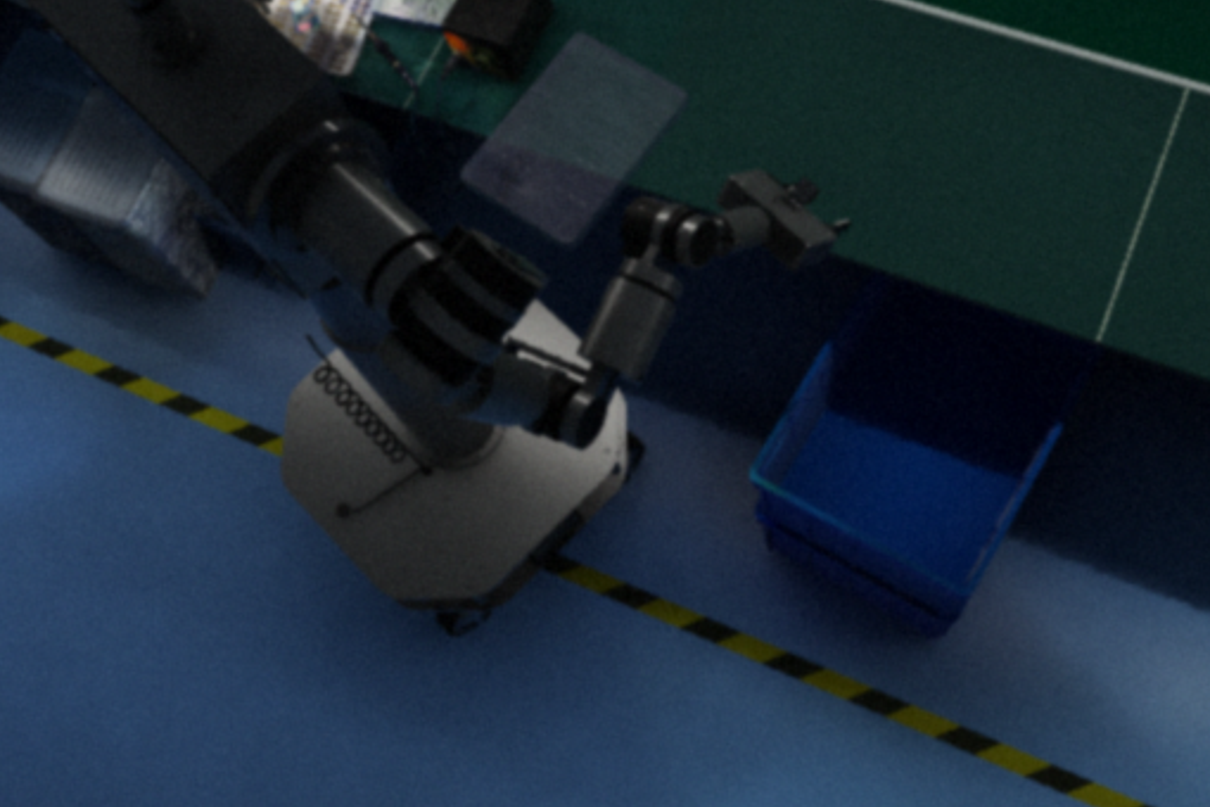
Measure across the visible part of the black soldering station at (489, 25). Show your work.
Physical size ≈ 15.1 cm
Edge pixels: (453, 6), (533, 48)
Size in the image = √((533 − 453)² + (48 − 6)²) = 90 px
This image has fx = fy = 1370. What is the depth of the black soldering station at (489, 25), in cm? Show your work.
Distance from the camera = focal length × physical size ÷ size in the image = 1370 × 15.1 ÷ 90 = 229.9 cm
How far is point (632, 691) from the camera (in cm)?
273.7
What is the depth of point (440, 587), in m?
2.47
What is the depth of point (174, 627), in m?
2.89
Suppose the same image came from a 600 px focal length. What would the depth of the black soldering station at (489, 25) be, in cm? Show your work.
Distance from the camera = focal length × physical size ÷ size in the image = 600 × 15.1 ÷ 90 = 100.7 cm
